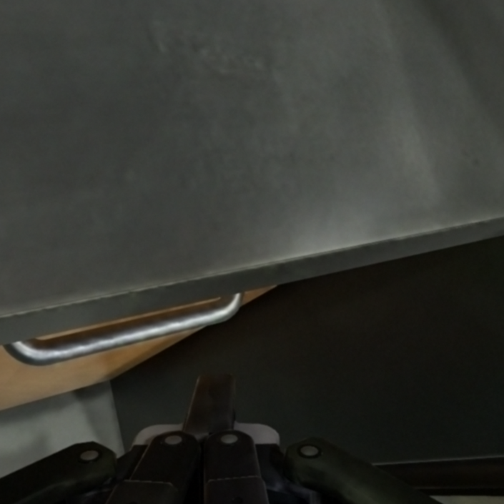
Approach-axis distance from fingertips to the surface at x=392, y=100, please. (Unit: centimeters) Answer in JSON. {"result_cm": 4.9}
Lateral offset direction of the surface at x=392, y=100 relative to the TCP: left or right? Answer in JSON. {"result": "right"}
